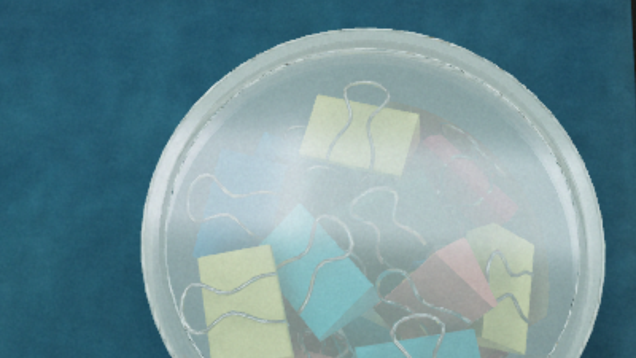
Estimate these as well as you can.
Is it the case that the surface at column 280, row 67 is closer to the camera than the surface at column 633, row 349?
Yes
Does the surface at column 215, row 46 sit beyond the 10 cm mark from the camera?
Yes
Roughly how far is the surface at column 215, row 46 from the surface at column 145, row 115 in the actual scene in cm?
3.6
Measure the straight-line distance from the surface at column 633, row 349 to the surface at column 404, row 13. Answer in cm.
13.9
What's the camera depth reading for the surface at column 145, row 115 in cm?
25.1
At what distance from the camera does the surface at column 404, row 13 appear in cm?
26.5
